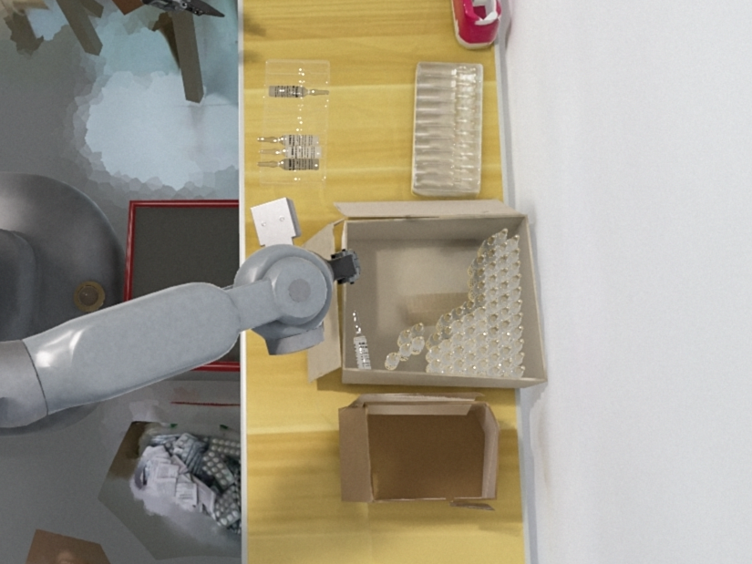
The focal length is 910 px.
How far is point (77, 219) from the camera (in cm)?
189.9
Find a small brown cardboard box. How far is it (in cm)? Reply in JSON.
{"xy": [419, 453], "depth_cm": 129.4}
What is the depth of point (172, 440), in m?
1.824
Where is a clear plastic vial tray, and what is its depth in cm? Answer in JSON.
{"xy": [292, 109], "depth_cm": 139.9}
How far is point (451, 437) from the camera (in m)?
1.296
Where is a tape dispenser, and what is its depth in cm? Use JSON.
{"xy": [474, 24], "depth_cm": 136.7}
